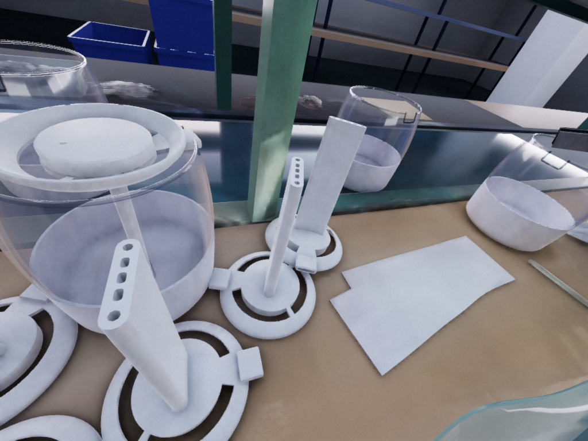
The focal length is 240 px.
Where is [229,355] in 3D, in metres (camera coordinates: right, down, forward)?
(-0.062, 0.129, 0.233)

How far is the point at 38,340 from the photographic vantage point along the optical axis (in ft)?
0.720

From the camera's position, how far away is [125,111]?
0.709ft

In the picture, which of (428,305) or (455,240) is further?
(455,240)

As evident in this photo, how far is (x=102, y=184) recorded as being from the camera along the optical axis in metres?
0.144

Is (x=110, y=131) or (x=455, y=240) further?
(x=455, y=240)

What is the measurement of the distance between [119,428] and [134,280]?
16.9cm

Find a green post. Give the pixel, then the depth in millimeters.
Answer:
[273,91], 247 millimeters

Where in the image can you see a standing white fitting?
(160, 390)

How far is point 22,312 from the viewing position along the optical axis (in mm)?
226

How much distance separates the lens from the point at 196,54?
169.5cm

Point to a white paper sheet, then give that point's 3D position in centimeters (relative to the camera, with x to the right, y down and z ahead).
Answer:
[382, 327], at (10.8, 12.9, 29.7)

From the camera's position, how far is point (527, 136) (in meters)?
1.105

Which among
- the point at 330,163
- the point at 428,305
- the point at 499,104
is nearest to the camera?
the point at 330,163

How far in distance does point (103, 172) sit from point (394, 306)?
0.336 m

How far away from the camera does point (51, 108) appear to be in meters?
0.191

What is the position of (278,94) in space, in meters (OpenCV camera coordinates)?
(-0.016, -0.130, 0.252)

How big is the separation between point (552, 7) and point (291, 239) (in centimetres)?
119.2

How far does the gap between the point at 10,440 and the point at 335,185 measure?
1.143 ft

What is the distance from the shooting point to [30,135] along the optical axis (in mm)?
176
